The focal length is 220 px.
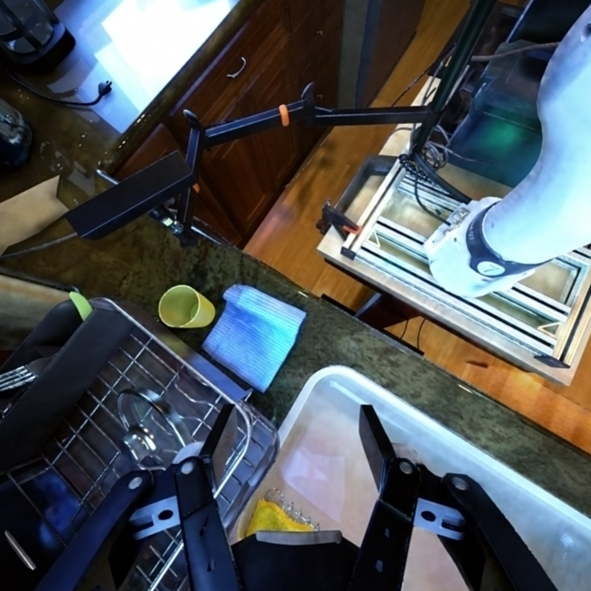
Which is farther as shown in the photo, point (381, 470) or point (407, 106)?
point (407, 106)

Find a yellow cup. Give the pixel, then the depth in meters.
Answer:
(179, 305), 0.446 meters

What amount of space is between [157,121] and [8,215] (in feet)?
1.53

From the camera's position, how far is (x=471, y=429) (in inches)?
14.78

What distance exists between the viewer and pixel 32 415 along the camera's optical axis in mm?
341

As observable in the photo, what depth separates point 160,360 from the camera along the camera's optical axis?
0.41 m

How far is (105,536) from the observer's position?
0.07 m

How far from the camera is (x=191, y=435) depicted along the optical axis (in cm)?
37.4

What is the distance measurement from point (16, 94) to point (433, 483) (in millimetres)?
1318

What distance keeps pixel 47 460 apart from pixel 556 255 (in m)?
0.86

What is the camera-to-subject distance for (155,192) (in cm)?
28.8

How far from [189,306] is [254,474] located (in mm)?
330

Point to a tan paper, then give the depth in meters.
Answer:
(19,216), 0.574 meters

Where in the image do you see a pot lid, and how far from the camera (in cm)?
(156, 433), 30.7 cm

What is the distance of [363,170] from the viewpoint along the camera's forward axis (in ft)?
1.87

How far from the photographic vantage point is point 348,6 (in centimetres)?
118.3

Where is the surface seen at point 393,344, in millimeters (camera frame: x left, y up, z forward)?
(-189, -96, 424)

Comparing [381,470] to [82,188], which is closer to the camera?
[381,470]

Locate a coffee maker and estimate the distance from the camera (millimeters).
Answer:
(37, 60), 706 millimeters

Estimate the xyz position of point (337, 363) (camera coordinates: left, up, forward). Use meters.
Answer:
(-0.082, -0.134, 0.425)

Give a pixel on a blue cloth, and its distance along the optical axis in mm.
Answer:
[237,339], 448 mm

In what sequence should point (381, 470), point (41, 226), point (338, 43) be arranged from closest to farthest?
point (381, 470), point (41, 226), point (338, 43)
